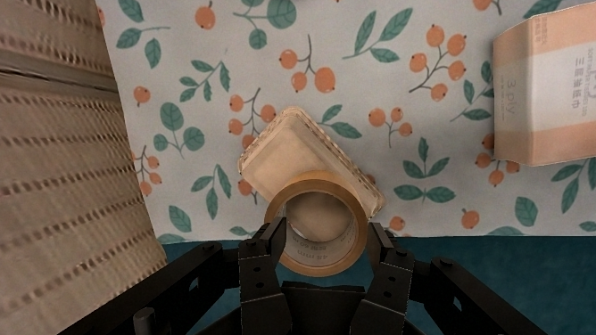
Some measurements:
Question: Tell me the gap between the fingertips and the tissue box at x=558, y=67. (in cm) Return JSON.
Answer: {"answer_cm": 26.4}

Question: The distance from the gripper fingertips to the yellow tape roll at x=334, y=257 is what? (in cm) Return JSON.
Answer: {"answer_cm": 8.5}

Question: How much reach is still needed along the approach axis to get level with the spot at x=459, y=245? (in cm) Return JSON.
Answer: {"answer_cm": 15.5}

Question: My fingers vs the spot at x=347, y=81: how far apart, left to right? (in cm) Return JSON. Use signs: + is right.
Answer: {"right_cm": 2.1}

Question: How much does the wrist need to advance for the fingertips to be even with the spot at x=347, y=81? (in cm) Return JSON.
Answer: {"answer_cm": 15.2}

